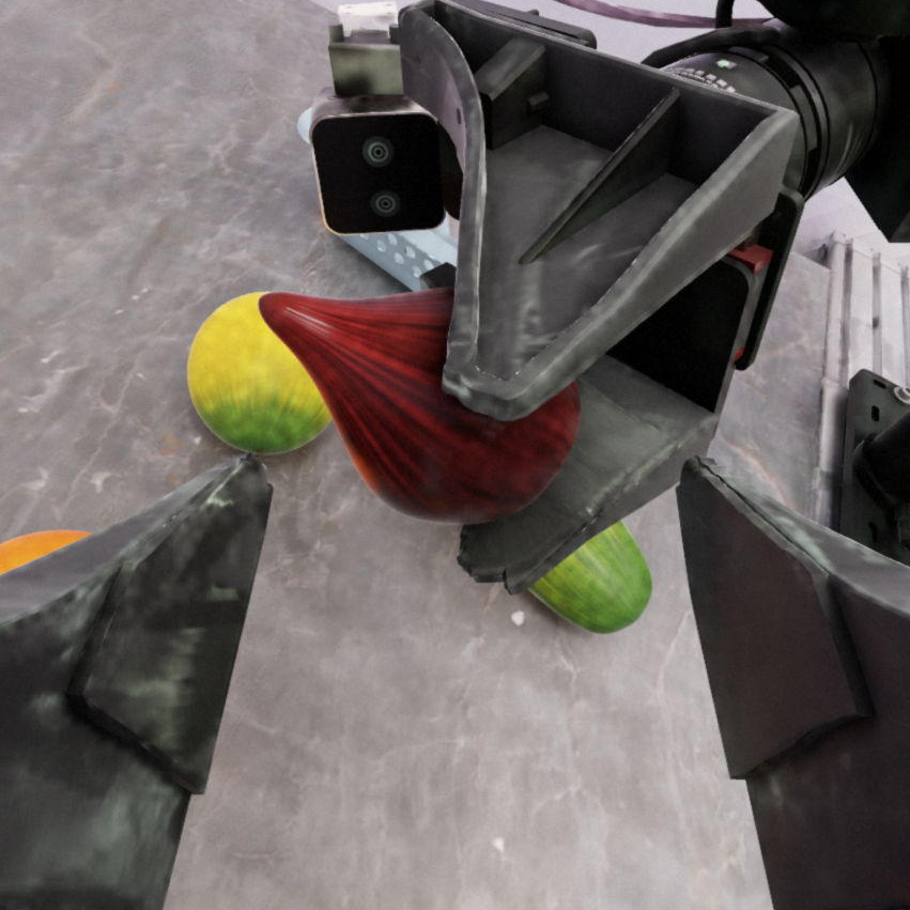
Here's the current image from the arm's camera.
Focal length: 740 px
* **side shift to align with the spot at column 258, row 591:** left 10 cm
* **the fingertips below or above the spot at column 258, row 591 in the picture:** above
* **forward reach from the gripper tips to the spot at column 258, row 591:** 5 cm
